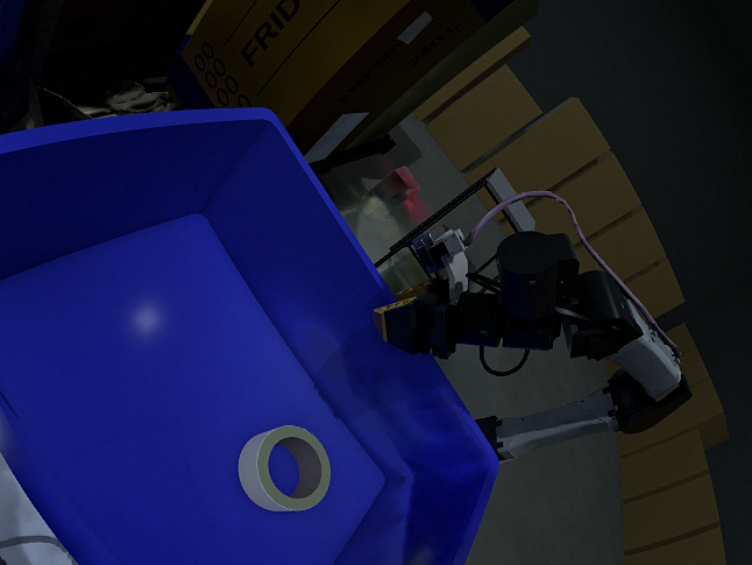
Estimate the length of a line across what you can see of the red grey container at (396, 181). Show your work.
Physical size ≈ 38.5 cm
Edge pixels: (363, 213), (412, 175)
Size in the image = √((412 - 363)² + (213 - 175)²) = 62 px
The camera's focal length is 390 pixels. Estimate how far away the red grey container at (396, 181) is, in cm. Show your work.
Distance = focal length · physical size / size in the image = 390 · 38.5 / 62 = 242.2 cm
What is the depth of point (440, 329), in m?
0.37
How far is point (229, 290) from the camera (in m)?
0.53
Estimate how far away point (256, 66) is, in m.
1.16
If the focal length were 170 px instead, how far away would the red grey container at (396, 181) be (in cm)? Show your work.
Distance = focal length · physical size / size in the image = 170 · 38.5 / 62 = 105.6 cm
